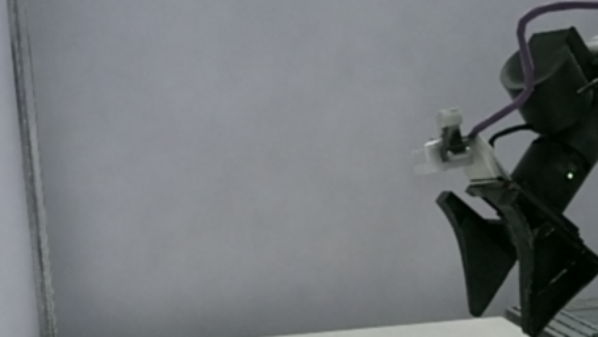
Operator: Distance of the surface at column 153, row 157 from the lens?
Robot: approx. 84.6 cm
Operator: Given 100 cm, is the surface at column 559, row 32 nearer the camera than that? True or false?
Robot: true
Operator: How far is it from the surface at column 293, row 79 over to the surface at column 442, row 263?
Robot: approx. 38.0 cm
